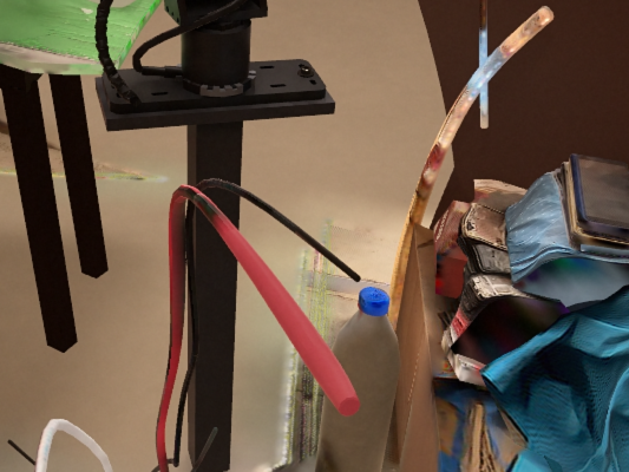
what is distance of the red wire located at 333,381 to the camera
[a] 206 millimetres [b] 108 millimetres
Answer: a
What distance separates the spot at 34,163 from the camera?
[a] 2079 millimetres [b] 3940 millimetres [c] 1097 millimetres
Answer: c
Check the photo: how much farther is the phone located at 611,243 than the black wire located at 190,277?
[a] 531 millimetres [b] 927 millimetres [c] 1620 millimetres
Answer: a
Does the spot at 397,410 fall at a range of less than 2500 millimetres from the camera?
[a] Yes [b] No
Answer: a
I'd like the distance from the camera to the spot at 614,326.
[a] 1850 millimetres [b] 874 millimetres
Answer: b
